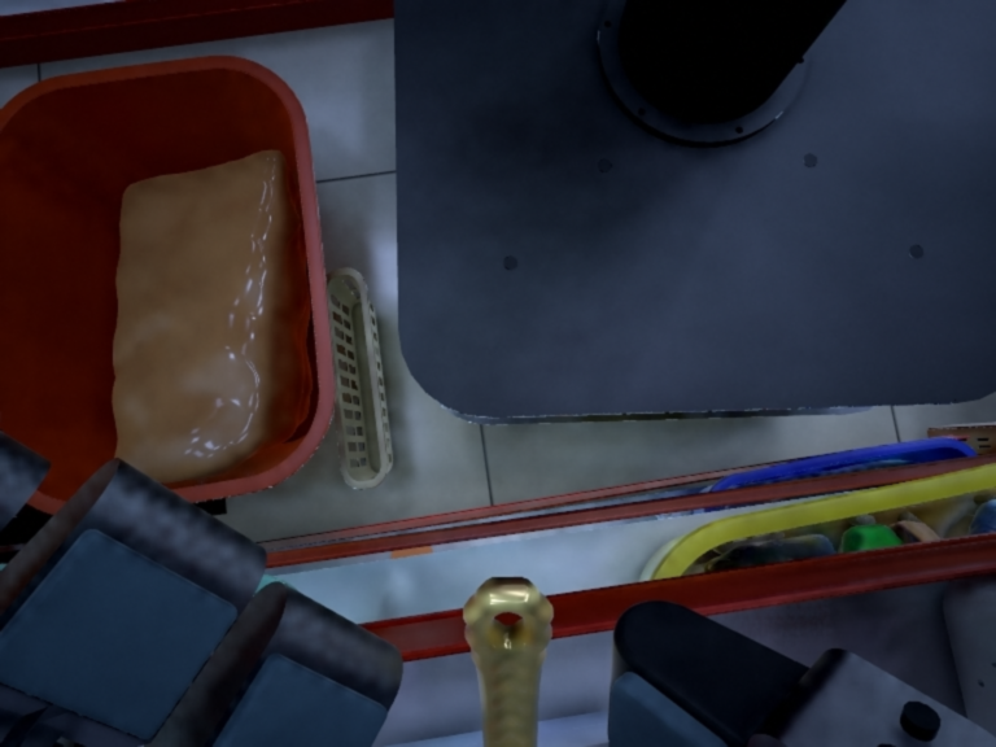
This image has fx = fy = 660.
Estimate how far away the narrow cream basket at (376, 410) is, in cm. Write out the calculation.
Real span ≈ 28.7 cm
Opposite edges: (342, 268), (370, 488)
Span in pixels = √((370 − 342)² + (488 − 268)²) = 222 px
Depth = focal length × real span / span in pixels = 660 × 28.7 / 222 = 85.3 cm
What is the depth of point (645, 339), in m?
0.579
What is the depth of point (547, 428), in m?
0.967
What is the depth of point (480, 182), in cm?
59.4
